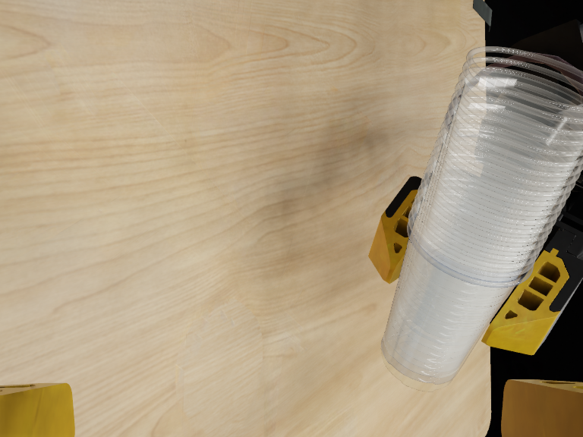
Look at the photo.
please estimate depth for the clear plastic cup at (416, 361)
Reply in plain English. In this image, the depth of the clear plastic cup at (416, 361) is roughly 36.8 cm.
Guess how far the spot at pixel (294, 147) is from the lens. Reply in plain English. The spot at pixel (294, 147) is at a depth of 46.5 cm.
How far away from the viewer does the spot at pixel (190, 36) sit? Reply in plain English. Along the camera's viewing axis, the spot at pixel (190, 36) is 38.0 cm out.
